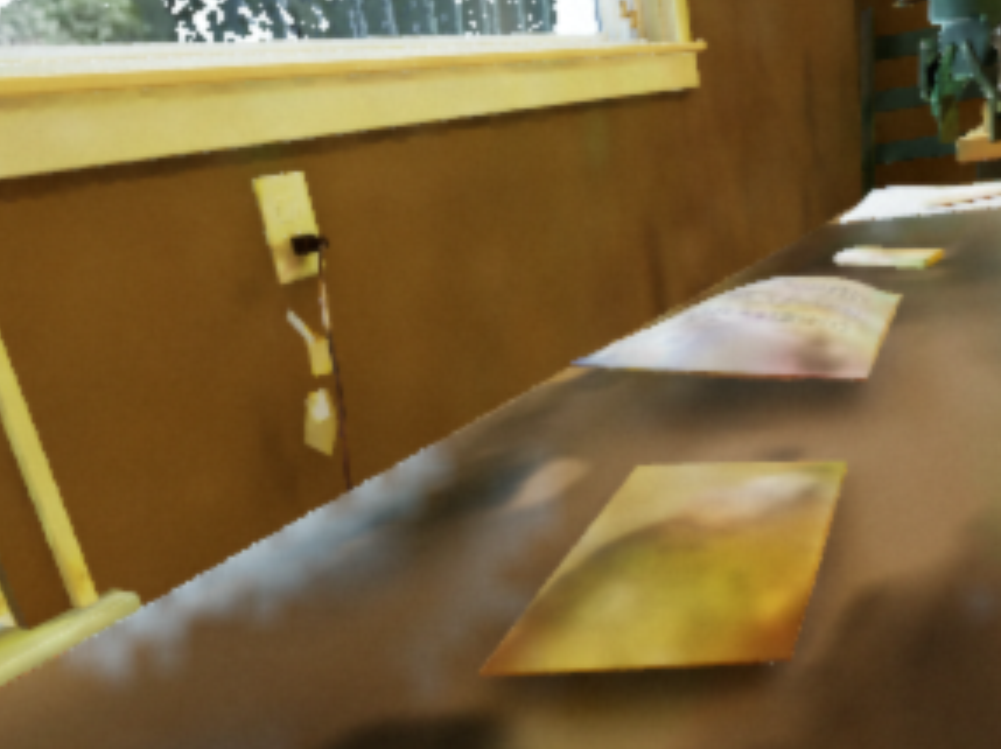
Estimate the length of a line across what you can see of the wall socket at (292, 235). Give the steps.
Real size ≈ 11.9 cm
Edge pixels: (277, 175), (303, 279)
Apparent size = √((303 − 277)² + (279 − 175)²) = 107 px
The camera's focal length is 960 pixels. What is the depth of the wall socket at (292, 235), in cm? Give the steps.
Distance = focal length × real size ÷ apparent size = 960 × 11.9 ÷ 107 = 106.8 cm
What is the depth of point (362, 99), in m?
1.170
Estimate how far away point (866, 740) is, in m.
0.214
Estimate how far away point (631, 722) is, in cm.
23.4
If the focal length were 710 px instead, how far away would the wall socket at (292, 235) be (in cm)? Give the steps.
Distance = focal length × real size ÷ apparent size = 710 × 11.9 ÷ 107 = 79.0 cm
